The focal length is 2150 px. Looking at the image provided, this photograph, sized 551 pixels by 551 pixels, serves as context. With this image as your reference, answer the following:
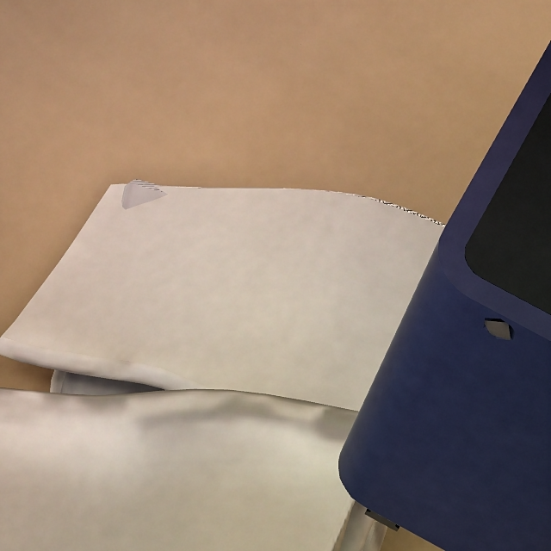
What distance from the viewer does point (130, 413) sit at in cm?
52.0

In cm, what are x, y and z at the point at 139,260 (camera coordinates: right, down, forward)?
(-3.8, -0.4, 60.3)

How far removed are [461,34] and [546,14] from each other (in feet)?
0.10

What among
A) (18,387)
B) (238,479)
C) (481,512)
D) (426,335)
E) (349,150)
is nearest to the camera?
(426,335)

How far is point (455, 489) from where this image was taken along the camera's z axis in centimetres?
37.9

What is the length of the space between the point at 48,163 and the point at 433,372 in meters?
0.32

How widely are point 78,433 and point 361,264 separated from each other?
0.10 meters

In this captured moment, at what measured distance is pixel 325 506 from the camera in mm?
485

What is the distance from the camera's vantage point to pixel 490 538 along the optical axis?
1.270ft

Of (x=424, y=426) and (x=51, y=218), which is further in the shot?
(x=51, y=218)

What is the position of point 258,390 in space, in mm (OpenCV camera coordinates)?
(-4, 29, 551)

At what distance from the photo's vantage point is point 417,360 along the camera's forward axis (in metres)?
0.35

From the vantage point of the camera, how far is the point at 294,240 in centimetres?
59.1

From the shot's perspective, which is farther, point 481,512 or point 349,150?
point 349,150

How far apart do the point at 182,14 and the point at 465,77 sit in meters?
0.09

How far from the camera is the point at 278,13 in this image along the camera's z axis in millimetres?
691

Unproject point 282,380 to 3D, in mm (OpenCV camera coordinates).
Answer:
(2, 27, 553)

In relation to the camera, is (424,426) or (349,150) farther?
(349,150)

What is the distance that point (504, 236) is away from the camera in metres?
0.34

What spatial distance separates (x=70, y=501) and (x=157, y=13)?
8.83 inches

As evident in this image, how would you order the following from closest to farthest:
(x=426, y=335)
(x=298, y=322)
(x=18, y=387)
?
(x=426, y=335), (x=298, y=322), (x=18, y=387)

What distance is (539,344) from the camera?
1.087 ft

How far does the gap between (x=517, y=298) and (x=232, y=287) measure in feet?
0.84
